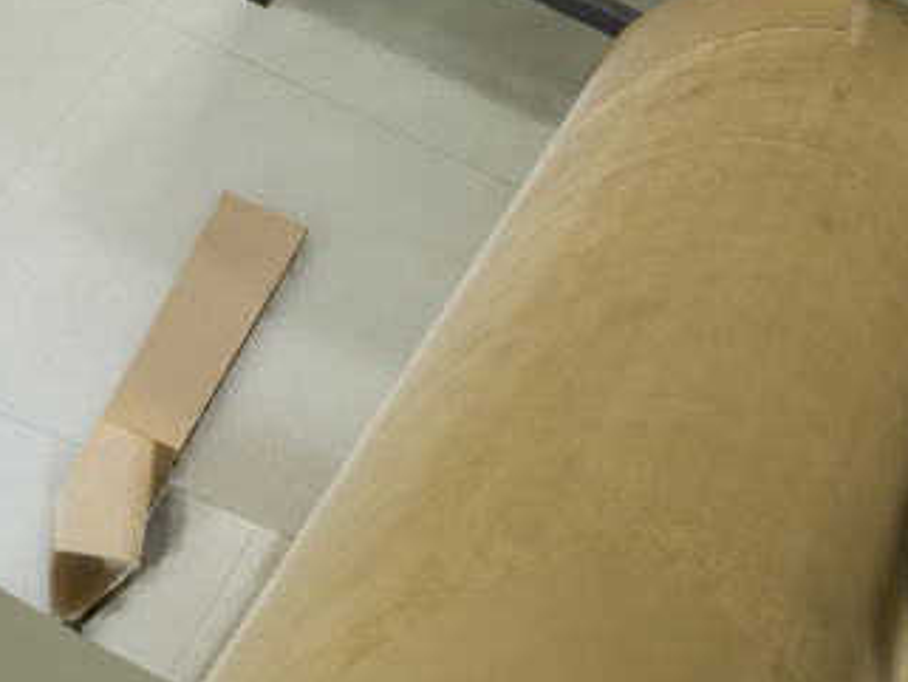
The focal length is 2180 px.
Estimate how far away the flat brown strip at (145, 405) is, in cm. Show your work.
True span ≈ 8.1 cm
Edge pixels: (116, 391), (194, 430)
Span in pixels = √((194 - 116)² + (430 - 391)²) = 87 px
Depth = focal length × true span / span in pixels = 2180 × 8.1 / 87 = 203.0 cm
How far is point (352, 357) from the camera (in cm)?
220.1
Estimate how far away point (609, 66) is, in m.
2.138
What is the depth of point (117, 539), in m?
1.901
